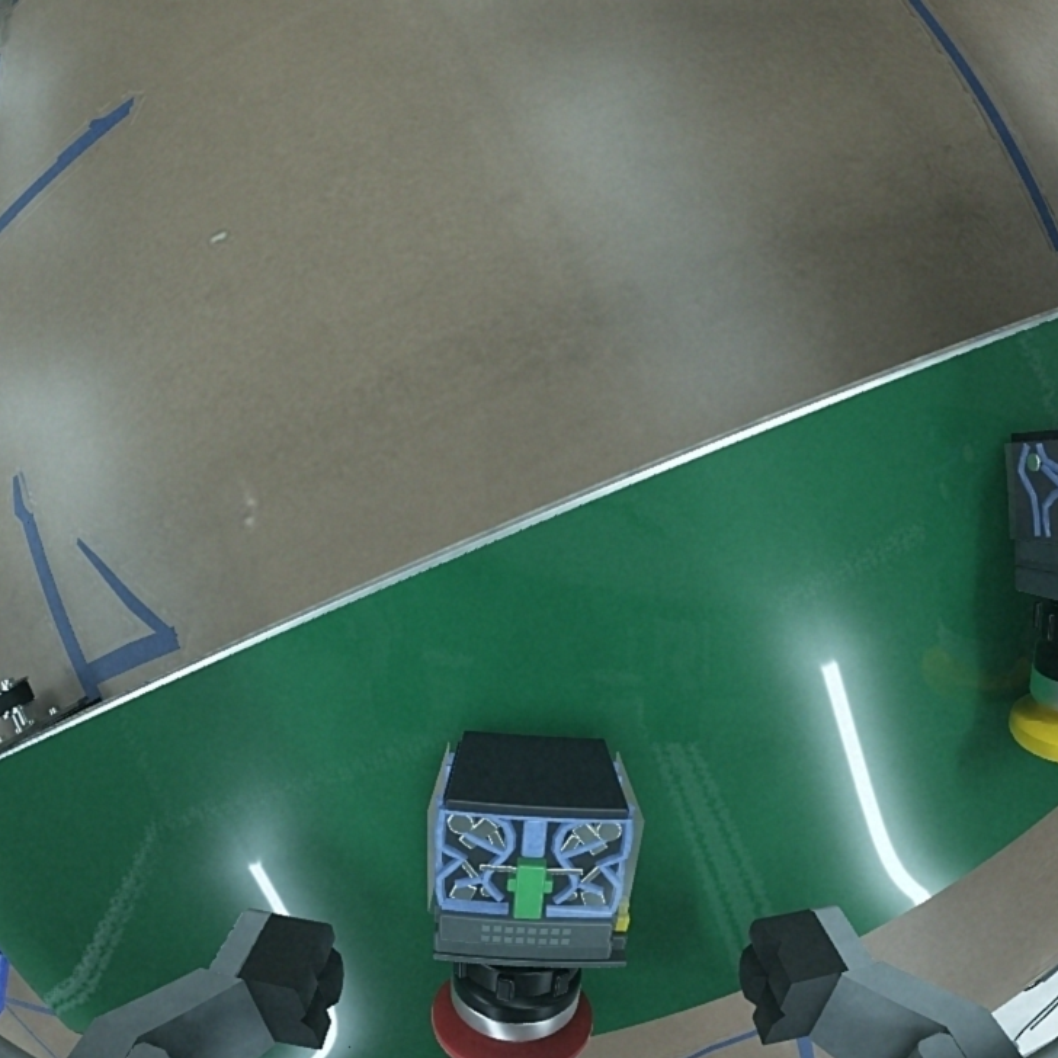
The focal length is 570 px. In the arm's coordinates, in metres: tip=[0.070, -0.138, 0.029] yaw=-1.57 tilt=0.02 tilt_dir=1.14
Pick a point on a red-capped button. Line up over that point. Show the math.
Red-capped button: at (550, 914)
Spot straight below the gripper: (543, 917)
Offset right in the picture: about 0.001 m
Offset up in the picture: about 0.000 m
Picture right, in the arm's axes = (cos(yaw), sin(yaw)) = (cos(-1.57), sin(-1.57)) = (0.001, -1.000)
Picture up, in the arm's axes = (-sin(yaw), cos(yaw)) = (1.000, 0.001)
Move = offset right * picture right + offset up * picture up = 0.001 * (0.001, -1.000) + 0.000 * (1.000, 0.001) = (0.000, -0.001) m
Target = tip + move = (0.070, -0.138) + (0.000, -0.001) = (0.070, -0.139) m
Length of the move = sqrt(0.000^2 + (-0.001)^2) = 0.001 m
Lined up before moving (within 0.02 m)? 0.001 < 0.02, so yes
